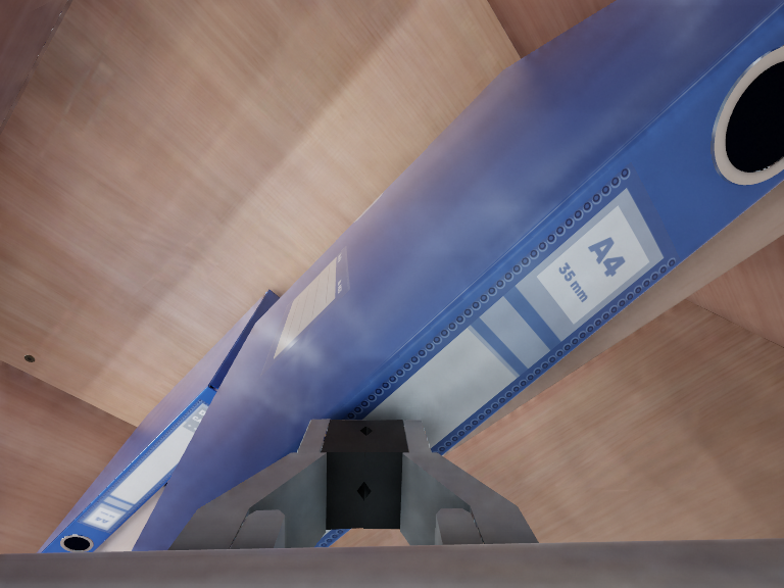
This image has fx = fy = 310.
Is the surface at (241, 118) to your left, gripper-wise? yes
what depth is the surface at (368, 147) at 16.1 inches
Before grasping the surface at (518, 174), what lateral and vertical alignment move is needed? right 1.9 inches; up 3.1 inches
How far is the surface at (241, 118) from the tool's pointing line, up or down, in the wrist camera image? up 9.0 inches
Vertically, in the gripper's view, how far is the surface at (368, 147) from the jaws' center line? up 8.0 inches
